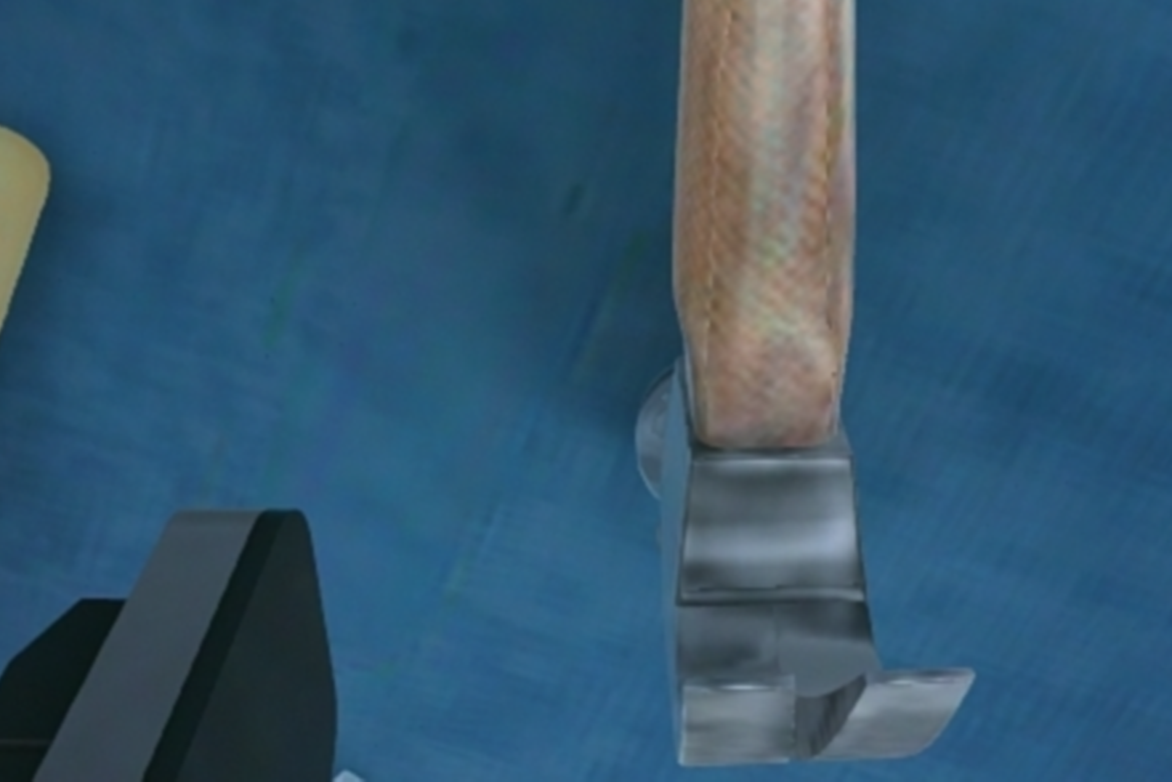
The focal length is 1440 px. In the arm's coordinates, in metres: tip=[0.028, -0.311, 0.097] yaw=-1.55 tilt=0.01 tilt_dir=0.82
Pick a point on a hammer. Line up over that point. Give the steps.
Hammer: pixel (726, 448)
Going straight down, the gripper lands at: (749, 245)
Offset right in the picture: about -0.002 m
Offset up in the picture: about -0.021 m
Picture right, in the arm's axes = (cos(yaw), sin(yaw)) = (cos(-1.55), sin(-1.55)) = (0.021, -1.000)
Picture up, in the arm's axes = (-sin(yaw), cos(yaw)) = (1.000, 0.021)
Move = offset right * picture right + offset up * picture up = -0.002 * (0.021, -1.000) + (-0.021) * (1.000, 0.021) = (-0.021, 0.002) m
New position = tip + move = (0.028, -0.311) + (-0.021, 0.002) = (0.007, -0.309) m
Distance to move = sqrt((-0.021)^2 + 0.002^2) = 0.021 m
Lined up already (within 0.02 m)? 0.021 >= 0.02, so no
